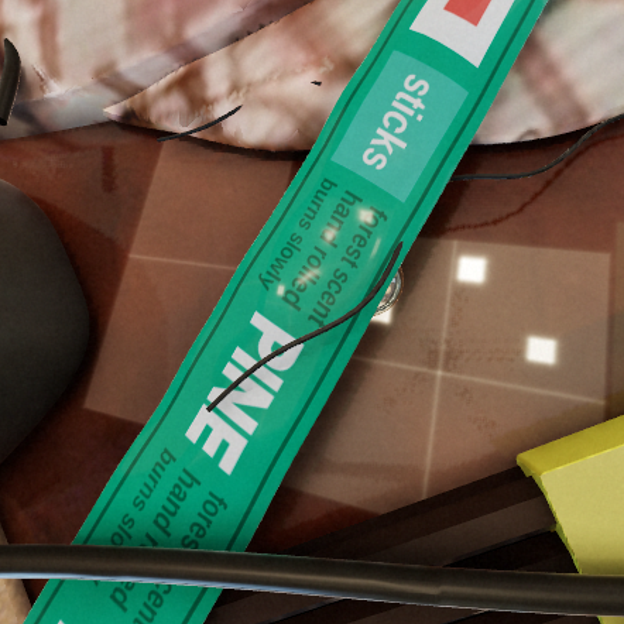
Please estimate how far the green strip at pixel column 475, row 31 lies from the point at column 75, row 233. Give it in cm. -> Looks like 13.6 centimetres.
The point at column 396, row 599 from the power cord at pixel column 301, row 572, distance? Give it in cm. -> Roughly 1.4 centimetres.
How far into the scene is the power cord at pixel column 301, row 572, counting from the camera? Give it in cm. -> I'd say 5.5 centimetres.
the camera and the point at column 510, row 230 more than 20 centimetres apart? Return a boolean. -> false
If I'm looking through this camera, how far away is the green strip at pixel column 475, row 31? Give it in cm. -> It's 7.6 centimetres away.
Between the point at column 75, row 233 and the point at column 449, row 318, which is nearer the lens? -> Should be the point at column 449, row 318.
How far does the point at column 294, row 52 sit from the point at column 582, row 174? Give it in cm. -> Roughly 8.4 centimetres.
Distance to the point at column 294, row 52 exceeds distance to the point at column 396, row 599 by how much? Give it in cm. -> The point at column 294, row 52 is 4.6 centimetres farther back.
